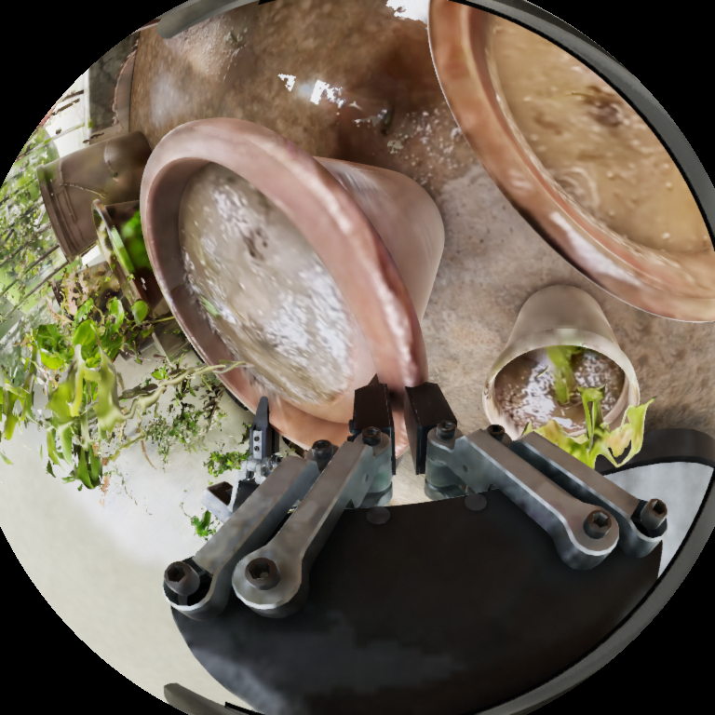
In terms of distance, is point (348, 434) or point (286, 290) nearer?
point (286, 290)

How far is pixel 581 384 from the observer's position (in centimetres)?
16.4

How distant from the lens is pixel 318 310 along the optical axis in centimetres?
14.6

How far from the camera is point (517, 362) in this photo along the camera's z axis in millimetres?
193

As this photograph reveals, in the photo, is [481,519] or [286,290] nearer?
[481,519]

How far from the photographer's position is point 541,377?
0.18m

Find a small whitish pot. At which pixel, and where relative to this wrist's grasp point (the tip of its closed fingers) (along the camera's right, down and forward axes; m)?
(572, 344), offset (0.121, -0.017, -0.001)

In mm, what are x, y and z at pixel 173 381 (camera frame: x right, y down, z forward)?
(-134, 17, 167)

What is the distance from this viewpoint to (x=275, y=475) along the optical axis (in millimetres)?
50

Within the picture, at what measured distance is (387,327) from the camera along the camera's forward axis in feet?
0.28

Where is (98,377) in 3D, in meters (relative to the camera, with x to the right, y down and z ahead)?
(-0.190, 0.015, 0.135)

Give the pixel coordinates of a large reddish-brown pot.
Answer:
(314,253)

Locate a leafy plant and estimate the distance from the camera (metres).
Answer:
[221, 457], 0.558 metres

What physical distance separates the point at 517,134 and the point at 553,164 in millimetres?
25

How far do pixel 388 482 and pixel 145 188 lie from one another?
0.711 feet

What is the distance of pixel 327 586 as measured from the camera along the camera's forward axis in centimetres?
3.2

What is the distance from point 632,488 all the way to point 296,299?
1.245 ft

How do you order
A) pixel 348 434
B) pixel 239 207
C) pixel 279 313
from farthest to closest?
pixel 348 434
pixel 279 313
pixel 239 207

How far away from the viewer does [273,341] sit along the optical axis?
0.632 feet

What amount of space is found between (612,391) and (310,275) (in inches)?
9.33
